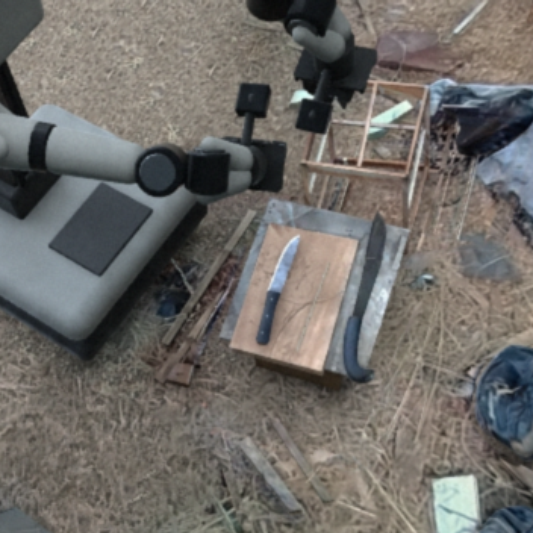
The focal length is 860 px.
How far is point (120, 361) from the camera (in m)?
1.998
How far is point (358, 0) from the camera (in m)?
2.331
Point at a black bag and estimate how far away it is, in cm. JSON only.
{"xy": [517, 112], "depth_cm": 205.1}
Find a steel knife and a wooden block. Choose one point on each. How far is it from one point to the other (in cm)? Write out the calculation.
Steel knife: at (268, 320), depth ≈ 174.8 cm
Wooden block: at (332, 289), depth ≈ 175.1 cm
Difference in the image plane ≈ 14.4 cm
Depth difference = 175.1 - 174.8 = 0.3 cm
Total distance = sqrt(difference in the image plane^2 + depth difference^2) = sqrt(14.4^2 + 0.3^2) = 14.4 cm
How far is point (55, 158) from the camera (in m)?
1.107
